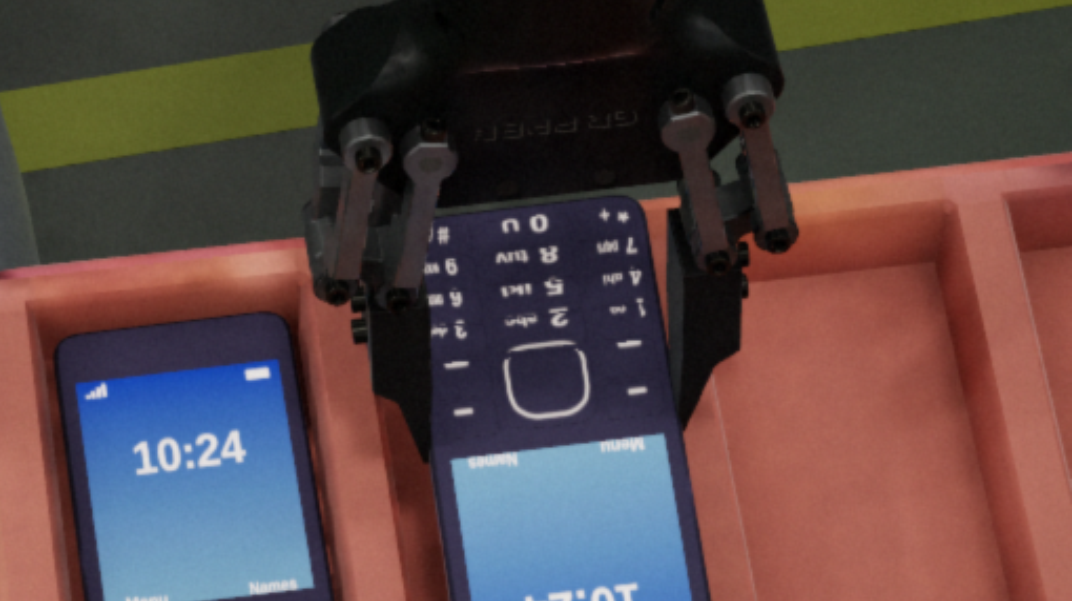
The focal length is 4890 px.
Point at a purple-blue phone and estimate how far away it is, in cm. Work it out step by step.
Pixel: (165, 578)
Edges: (71, 511), (314, 479)
Size in the image = sqrt((314 - 71)**2 + (511 - 479)**2) = 245 px
Actual size ~ 5.5 cm
Distance = focal length * actual size / size in the image = 4890 * 5.5 / 245 = 109.8 cm
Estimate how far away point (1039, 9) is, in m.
2.108
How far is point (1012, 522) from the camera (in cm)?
109.5
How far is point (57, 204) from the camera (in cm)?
205.1
